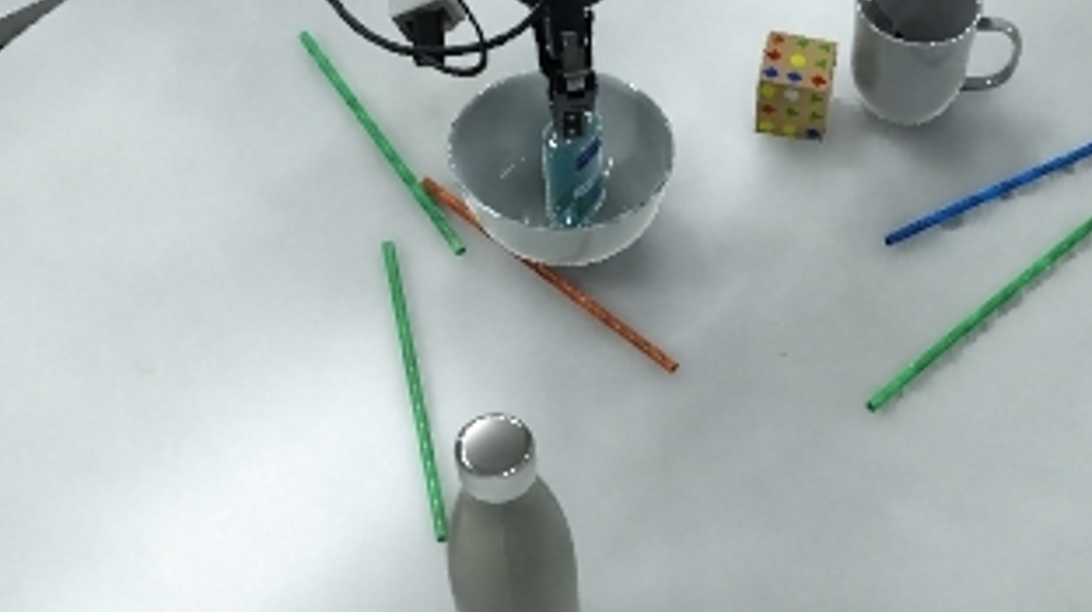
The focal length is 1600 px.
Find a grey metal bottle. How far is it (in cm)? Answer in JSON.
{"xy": [512, 585], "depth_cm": 82.8}
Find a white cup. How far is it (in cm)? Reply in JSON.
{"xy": [932, 36], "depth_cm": 124.6}
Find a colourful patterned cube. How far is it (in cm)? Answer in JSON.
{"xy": [789, 85], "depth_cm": 118.2}
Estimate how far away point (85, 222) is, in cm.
114.3
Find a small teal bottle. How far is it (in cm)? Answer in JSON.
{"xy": [565, 162], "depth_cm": 109.1}
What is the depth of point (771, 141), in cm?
122.4
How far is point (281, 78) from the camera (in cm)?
122.7
